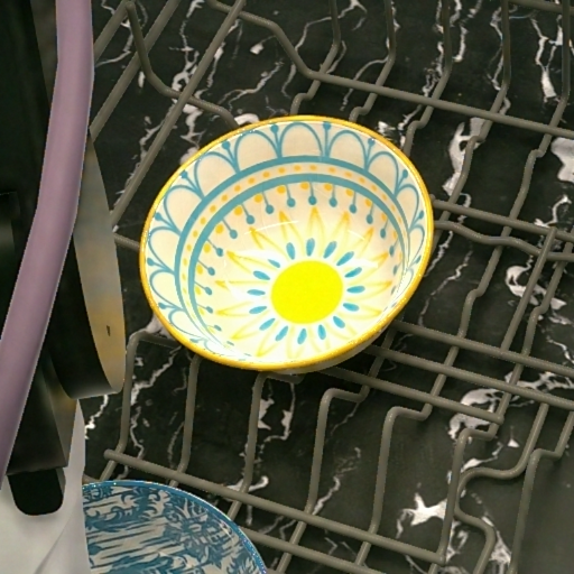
1. Under 40 centimetres from the camera, the dark wire dish rack near [479, 348]?
no
2. distance camera the point at [311, 132]
Round it. Spell it out.
eighty-two centimetres
3. I want to know how far the point at [166, 240] is from the camera. Round it. Spell it out.
eighty-one centimetres
4. Distance of the point at [257, 329] relative to the dark wire dish rack near [479, 348]? Round it. Spell it out.
ten centimetres
